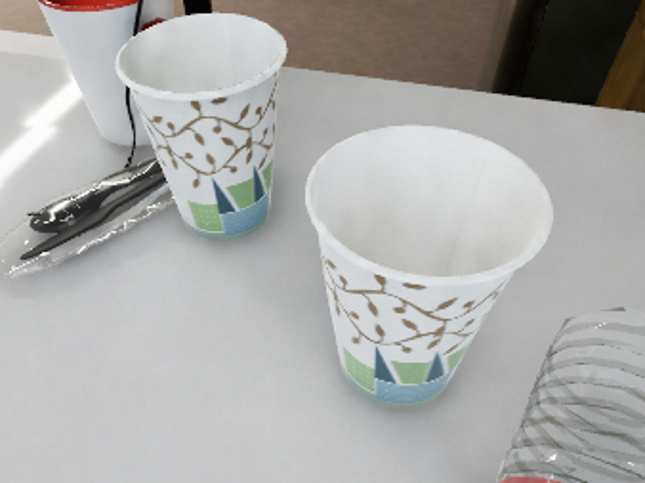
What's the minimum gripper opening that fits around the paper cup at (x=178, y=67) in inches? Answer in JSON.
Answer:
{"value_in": 2.9}
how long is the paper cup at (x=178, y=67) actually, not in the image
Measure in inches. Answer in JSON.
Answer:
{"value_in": 4.7}
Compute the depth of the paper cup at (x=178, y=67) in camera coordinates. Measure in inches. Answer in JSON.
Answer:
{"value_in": 12.2}
